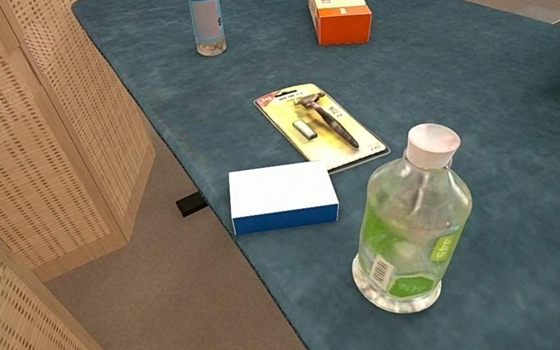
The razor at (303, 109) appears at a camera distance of 50.8 centimeters.
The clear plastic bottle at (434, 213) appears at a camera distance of 22.1 centimeters.
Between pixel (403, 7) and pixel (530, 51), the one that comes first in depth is pixel (530, 51).
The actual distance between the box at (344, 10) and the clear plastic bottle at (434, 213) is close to 52.8 centimeters.
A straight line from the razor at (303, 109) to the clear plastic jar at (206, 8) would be 26.1 centimeters long.
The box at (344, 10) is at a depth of 64.7 centimeters.
